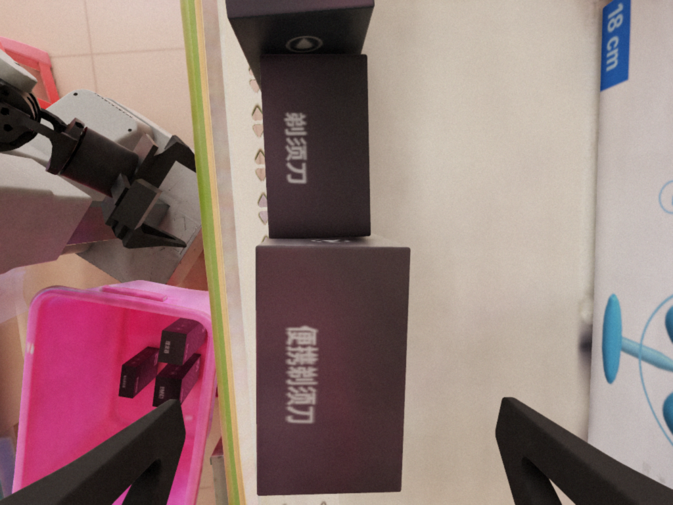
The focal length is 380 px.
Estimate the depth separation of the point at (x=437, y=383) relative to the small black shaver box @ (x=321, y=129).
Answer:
Around 11.3 cm
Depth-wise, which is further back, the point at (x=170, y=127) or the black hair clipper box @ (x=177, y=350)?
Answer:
The point at (x=170, y=127)
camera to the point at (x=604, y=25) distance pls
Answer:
Around 21.4 cm
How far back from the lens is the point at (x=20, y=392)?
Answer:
Around 154.5 cm
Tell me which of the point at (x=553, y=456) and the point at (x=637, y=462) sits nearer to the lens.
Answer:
The point at (x=553, y=456)
